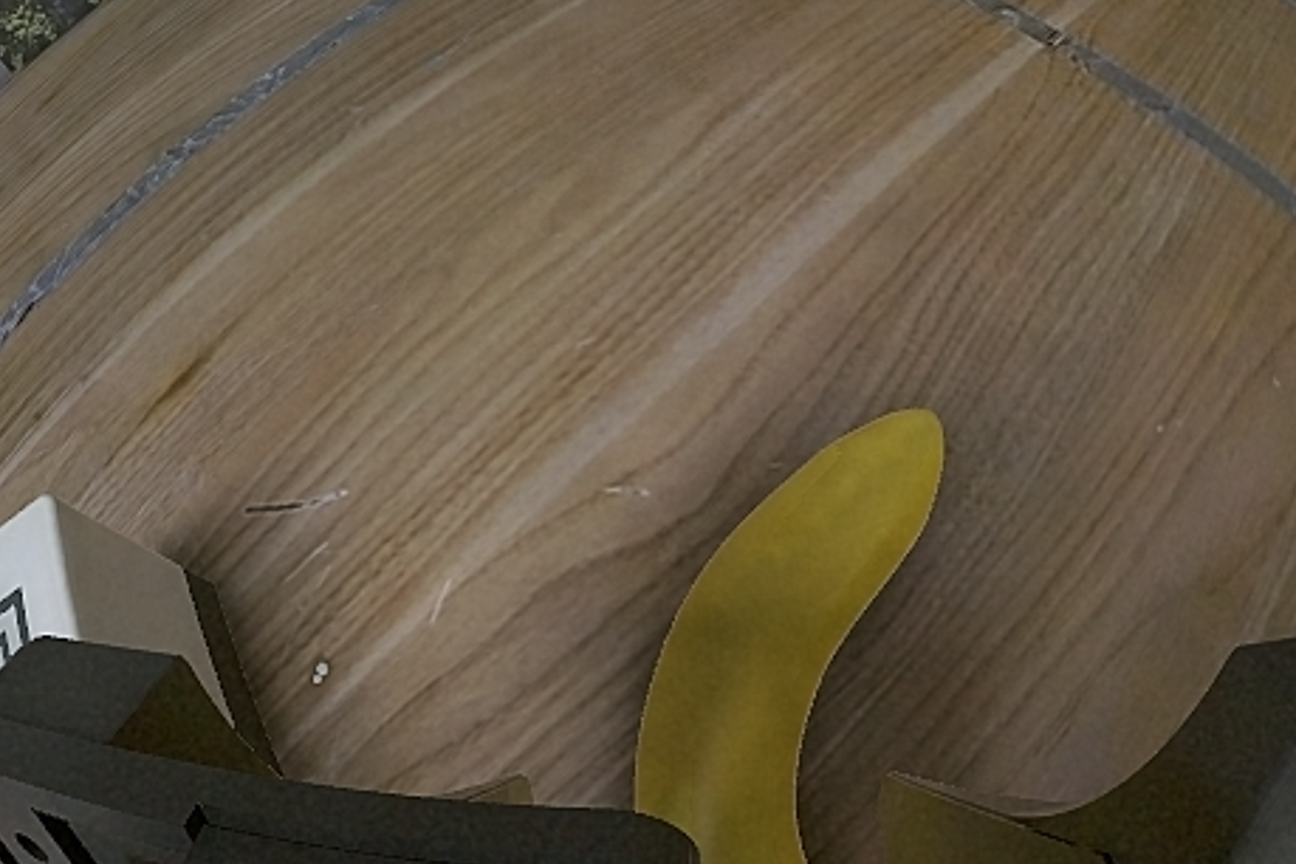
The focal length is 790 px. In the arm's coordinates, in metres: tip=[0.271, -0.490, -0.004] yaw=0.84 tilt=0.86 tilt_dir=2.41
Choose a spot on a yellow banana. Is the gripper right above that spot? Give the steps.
Yellow banana: at (811, 535)
Going straight down, the gripper lands at: (706, 794)
Error right in the picture ≈ 0.026 m
Error up in the picture ≈ 0.059 m
Picture right, in the arm's axes = (cos(yaw), sin(yaw)) = (cos(0.84), sin(0.84)) = (0.667, 0.745)
Picture up, in the arm's axes = (-sin(yaw), cos(yaw)) = (-0.745, 0.667)
Move = error right × picture right + error up × picture up = 0.026 × (0.667, 0.745) + 0.059 × (-0.745, 0.667) = (-0.027, 0.059) m
New position = tip + move = (0.271, -0.490) + (-0.027, 0.059) = (0.244, -0.431) m
Distance to move = √((-0.027)² + 0.059²) = 0.065 m
Lined up (within 0.02 m)? 0.065 ≥ 0.02, so no
